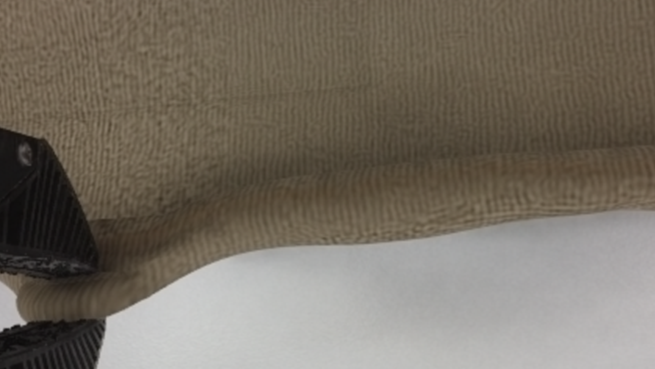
relative depth the point at (199,354) wrt the point at (419,27) = 10.4 cm
measured depth of the point at (313,250) = 30.2 cm
the point at (635,302) vs the point at (377,21) farther = the point at (635,302)
farthest of the point at (83,113) and the point at (501,282) = the point at (501,282)
